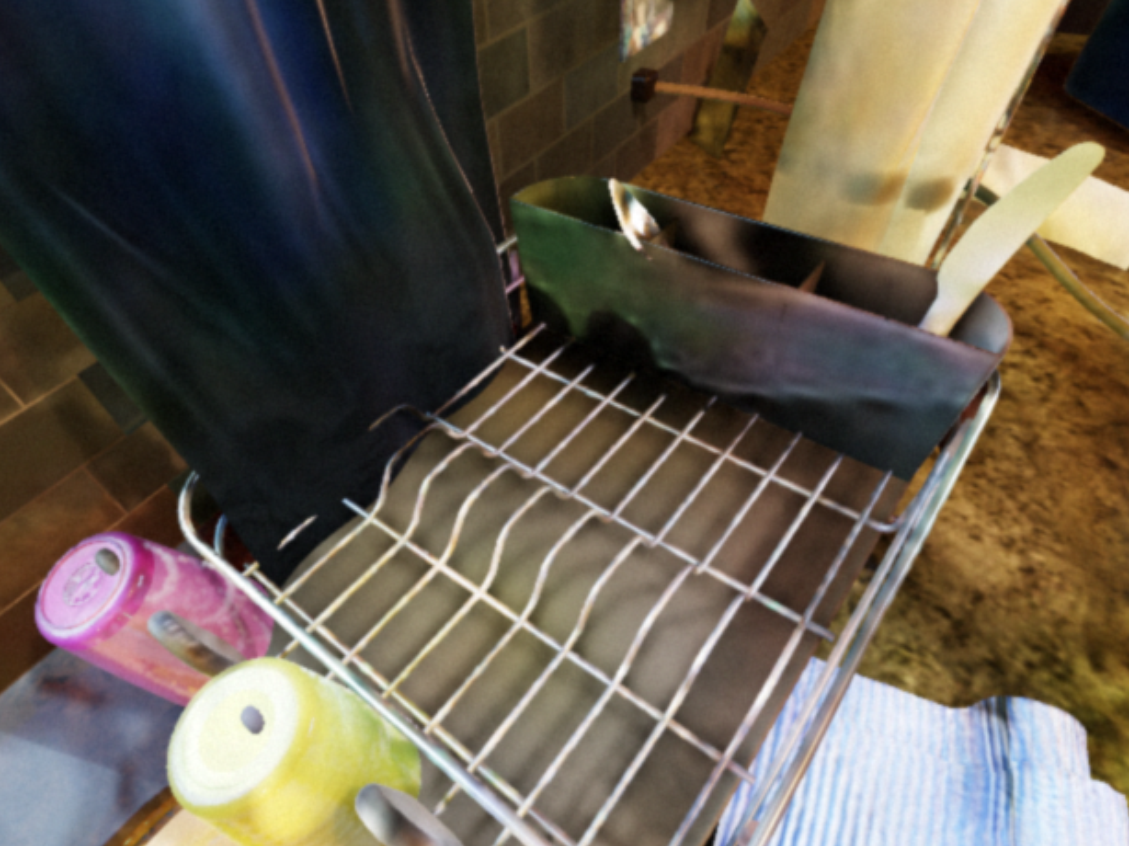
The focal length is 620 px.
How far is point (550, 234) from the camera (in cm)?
42.2
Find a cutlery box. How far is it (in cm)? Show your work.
Location: (734, 298)
Edges: (509, 200), (972, 397)
Apparent size = sqrt((972 - 509)**2 + (397 - 200)**2) = 503 px
Real size ~ 30.1 cm
Depth = focal length * real size / apparent size = 620 * 30.1 / 503 = 37.1 cm
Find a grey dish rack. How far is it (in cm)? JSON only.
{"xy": [675, 600], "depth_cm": 36.5}
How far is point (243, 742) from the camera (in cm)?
21.6
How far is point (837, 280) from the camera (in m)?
0.372
